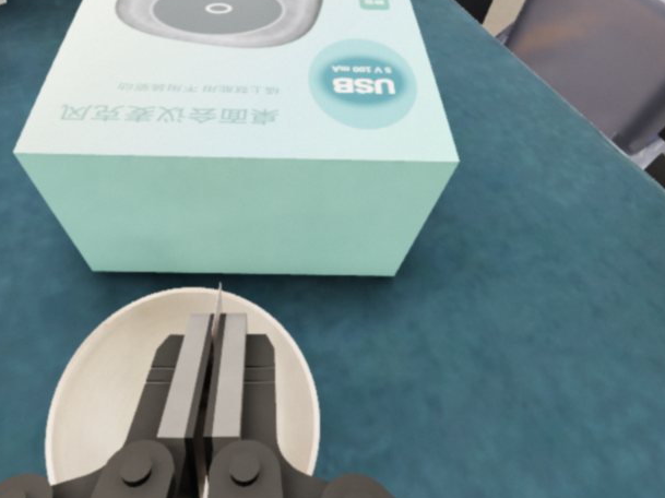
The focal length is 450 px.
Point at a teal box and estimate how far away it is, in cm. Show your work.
Pixel: (251, 156)
Opposite edges: (34, 105), (444, 112)
Size in pixels = sqrt((444 - 34)**2 + (112 - 105)**2) = 410 px
Real size ~ 16.1 cm
Distance from the camera = focal length * real size / size in pixels = 450 * 16.1 / 410 = 17.7 cm
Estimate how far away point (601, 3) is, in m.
0.442
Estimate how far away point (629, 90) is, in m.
0.440
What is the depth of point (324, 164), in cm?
16.6
